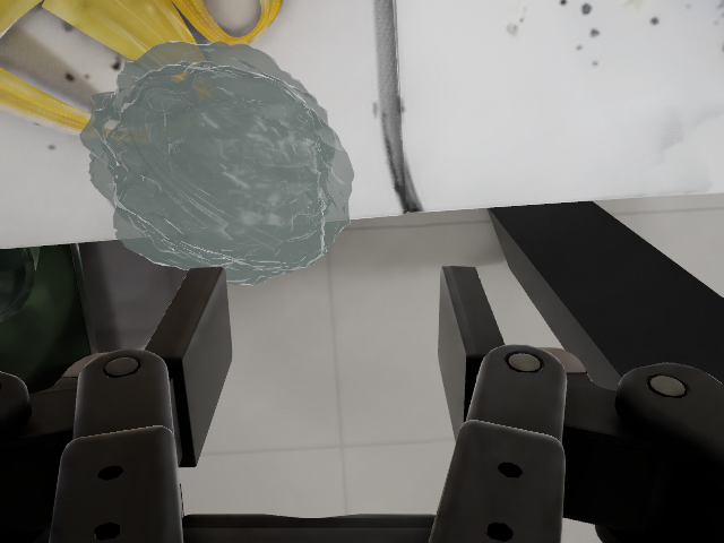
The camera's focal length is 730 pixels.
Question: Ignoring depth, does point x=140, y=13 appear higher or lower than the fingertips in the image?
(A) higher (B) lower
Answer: A

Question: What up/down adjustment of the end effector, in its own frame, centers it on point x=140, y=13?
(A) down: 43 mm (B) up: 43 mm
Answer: B

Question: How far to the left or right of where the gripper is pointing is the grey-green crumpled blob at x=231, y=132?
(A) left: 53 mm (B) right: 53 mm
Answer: A

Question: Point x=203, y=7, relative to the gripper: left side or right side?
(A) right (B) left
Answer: B

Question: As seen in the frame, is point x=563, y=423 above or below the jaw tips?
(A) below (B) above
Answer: A

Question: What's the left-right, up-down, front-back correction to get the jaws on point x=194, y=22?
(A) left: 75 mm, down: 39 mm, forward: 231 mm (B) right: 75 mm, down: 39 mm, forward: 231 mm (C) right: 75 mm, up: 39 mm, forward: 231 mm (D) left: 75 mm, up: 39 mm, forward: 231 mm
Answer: D

